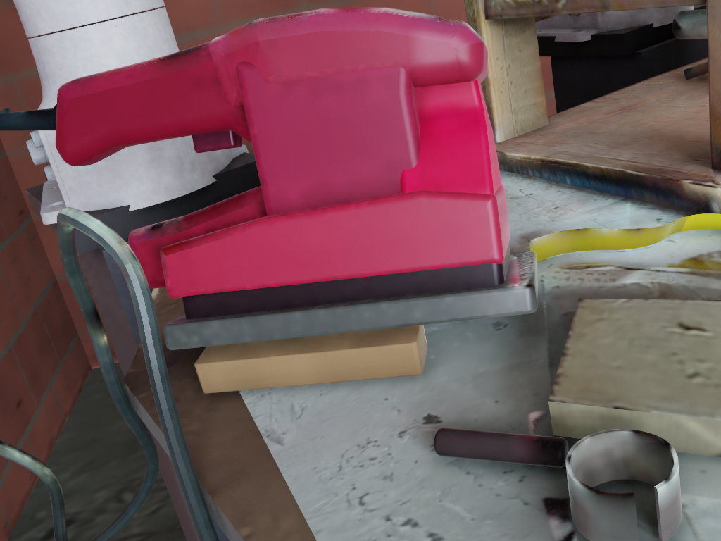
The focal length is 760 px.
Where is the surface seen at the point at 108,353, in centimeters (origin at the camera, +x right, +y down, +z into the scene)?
(-11.4, 3.8, 34.5)

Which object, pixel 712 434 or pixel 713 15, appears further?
pixel 713 15

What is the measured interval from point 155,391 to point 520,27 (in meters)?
0.414

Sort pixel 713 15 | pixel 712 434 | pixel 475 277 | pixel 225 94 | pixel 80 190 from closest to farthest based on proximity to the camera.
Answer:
1. pixel 712 434
2. pixel 475 277
3. pixel 225 94
4. pixel 713 15
5. pixel 80 190

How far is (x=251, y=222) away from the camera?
33.3 centimetres

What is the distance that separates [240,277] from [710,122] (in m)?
0.258

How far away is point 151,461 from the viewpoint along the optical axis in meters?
0.393

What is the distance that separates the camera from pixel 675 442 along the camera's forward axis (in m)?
0.240

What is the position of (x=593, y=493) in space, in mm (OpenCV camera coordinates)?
(63, 60, 206)

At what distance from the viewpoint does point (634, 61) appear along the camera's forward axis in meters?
0.863

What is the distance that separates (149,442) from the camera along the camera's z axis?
1.257 ft

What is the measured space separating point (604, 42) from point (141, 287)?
2.489 feet

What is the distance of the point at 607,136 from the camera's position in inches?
20.27

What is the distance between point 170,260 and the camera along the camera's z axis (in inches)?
13.47

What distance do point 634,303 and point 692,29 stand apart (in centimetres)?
38.1

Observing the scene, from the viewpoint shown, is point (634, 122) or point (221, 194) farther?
point (221, 194)

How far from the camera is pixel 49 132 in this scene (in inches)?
23.43
